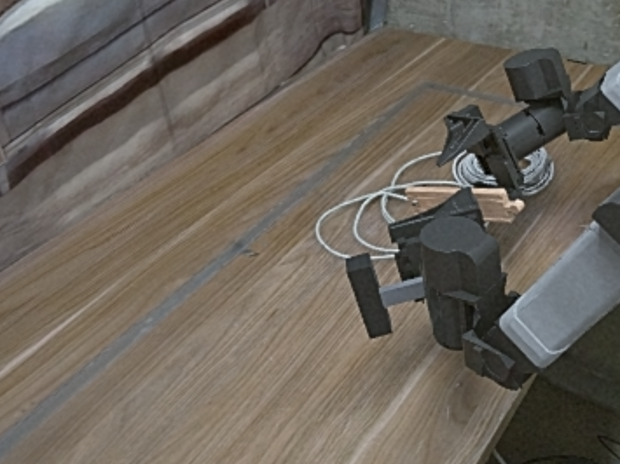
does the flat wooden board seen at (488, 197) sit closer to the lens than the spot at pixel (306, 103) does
yes
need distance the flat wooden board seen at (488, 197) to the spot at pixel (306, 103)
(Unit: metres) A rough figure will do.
Looks like 0.7 m.
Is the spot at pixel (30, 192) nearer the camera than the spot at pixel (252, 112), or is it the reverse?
That's the spot at pixel (30, 192).
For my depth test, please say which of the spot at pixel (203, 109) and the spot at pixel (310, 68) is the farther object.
The spot at pixel (310, 68) is further away.
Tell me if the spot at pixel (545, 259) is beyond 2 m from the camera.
no
